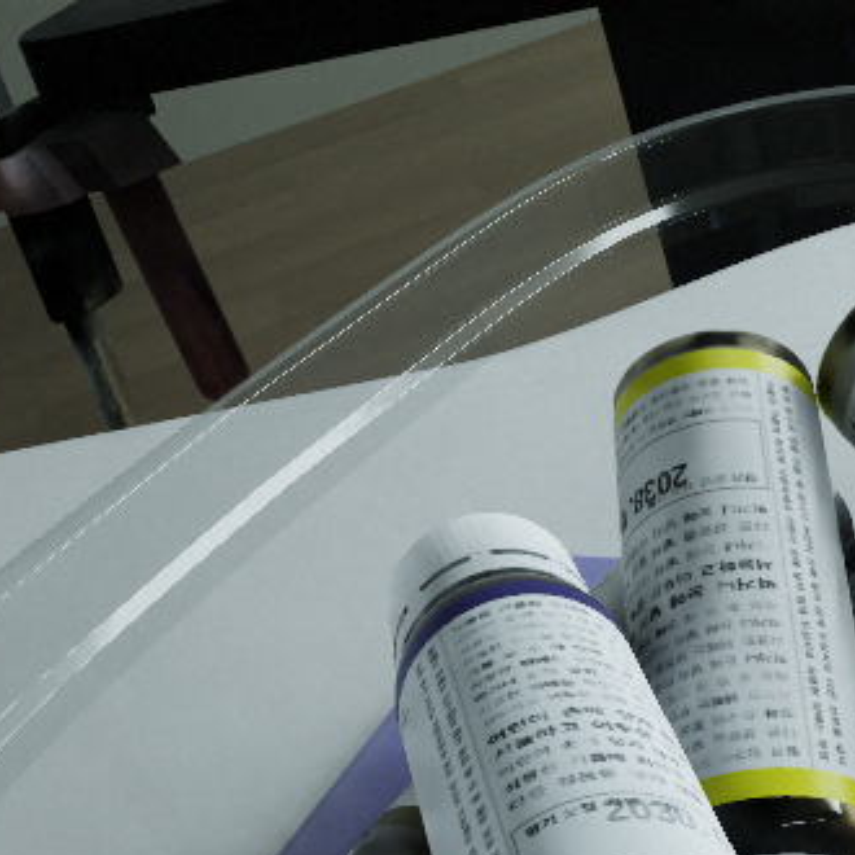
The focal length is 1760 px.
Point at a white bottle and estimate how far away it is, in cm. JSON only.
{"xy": [589, 832], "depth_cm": 13.2}
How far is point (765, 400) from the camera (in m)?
0.191
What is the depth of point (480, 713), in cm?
15.1
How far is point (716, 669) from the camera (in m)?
0.169
